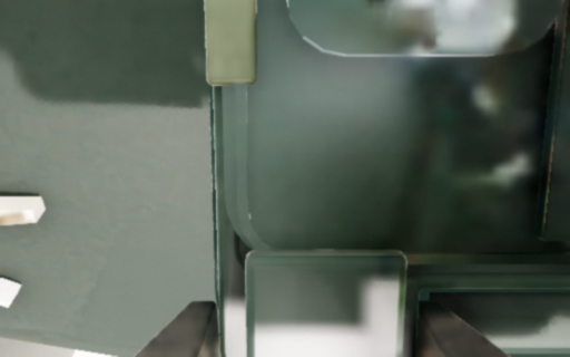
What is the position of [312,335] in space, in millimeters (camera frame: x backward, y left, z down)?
(-69, -4, 23)

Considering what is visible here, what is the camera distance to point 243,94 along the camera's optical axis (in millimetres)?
64

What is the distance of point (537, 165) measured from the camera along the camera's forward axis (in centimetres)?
6.7

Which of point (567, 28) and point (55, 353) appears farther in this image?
point (55, 353)

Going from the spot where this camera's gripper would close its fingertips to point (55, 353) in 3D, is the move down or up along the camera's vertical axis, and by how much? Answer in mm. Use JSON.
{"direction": "down", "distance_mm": 89}

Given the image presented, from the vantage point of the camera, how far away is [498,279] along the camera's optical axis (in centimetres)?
7.1

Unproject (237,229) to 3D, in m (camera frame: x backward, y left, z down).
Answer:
(-0.069, 0.007, 0.008)

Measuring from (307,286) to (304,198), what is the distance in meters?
0.01

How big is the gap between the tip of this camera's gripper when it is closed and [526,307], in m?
0.04

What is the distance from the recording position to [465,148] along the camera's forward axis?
67 millimetres

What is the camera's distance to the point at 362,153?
67mm

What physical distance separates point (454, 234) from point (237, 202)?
3.3cm

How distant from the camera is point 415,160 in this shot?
0.220 ft

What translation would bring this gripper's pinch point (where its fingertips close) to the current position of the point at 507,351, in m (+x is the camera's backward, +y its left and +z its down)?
(-0.002, -0.037, 0.005)

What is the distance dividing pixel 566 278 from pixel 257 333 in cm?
4.8

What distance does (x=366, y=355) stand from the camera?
7.0 centimetres

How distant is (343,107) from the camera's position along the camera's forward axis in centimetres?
6.6

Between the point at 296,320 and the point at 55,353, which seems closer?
the point at 296,320

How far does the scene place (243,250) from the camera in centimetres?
7.1

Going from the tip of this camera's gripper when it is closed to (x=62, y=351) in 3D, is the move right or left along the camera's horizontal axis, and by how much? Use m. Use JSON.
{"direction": "left", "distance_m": 0.159}

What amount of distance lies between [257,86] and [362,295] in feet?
0.11

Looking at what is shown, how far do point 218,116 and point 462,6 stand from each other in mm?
36

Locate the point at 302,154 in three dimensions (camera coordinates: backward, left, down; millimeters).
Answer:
(-67, -2, -3)

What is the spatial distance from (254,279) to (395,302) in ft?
0.07
